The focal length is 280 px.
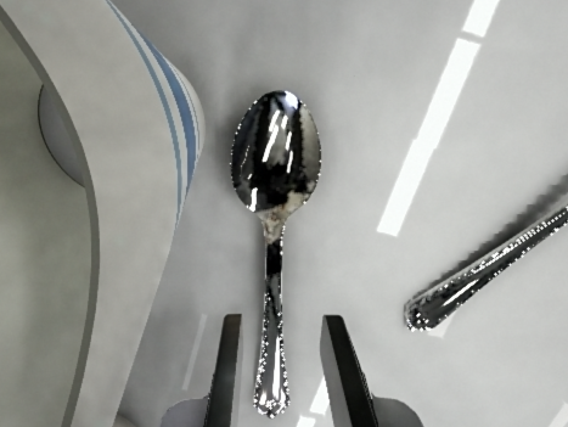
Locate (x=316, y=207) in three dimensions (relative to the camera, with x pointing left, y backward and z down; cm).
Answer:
(-1.4, -12.9, -0.5)

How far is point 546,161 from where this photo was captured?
0.429ft

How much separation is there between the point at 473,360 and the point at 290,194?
0.140m

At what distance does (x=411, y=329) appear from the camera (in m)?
0.156

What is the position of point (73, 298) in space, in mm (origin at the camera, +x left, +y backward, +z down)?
(49, -65, 19)

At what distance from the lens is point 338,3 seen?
9.8cm

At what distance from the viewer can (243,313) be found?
0.148 meters

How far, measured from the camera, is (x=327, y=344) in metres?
0.103

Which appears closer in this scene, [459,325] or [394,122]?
[394,122]

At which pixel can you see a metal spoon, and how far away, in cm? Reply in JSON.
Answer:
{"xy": [282, 186], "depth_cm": 12.1}

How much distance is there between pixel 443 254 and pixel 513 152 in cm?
5.4

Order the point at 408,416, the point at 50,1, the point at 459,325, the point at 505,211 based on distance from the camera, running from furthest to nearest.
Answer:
the point at 459,325
the point at 505,211
the point at 408,416
the point at 50,1

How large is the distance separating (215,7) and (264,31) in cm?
2.0

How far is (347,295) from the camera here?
0.149m

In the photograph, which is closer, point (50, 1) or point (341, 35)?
point (50, 1)

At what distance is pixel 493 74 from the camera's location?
11.4cm

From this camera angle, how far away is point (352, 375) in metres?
0.088

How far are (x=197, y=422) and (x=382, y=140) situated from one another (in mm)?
114
